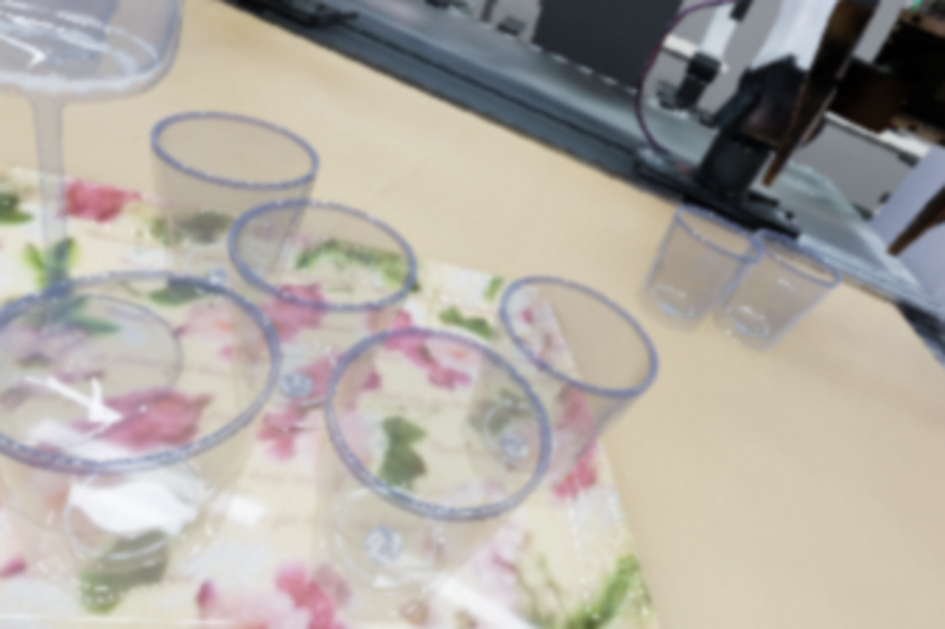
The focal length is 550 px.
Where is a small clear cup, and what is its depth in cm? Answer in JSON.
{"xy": [121, 445], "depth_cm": 17.2}
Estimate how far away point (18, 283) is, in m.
0.222
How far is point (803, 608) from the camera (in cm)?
23.3
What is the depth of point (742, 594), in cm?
22.8
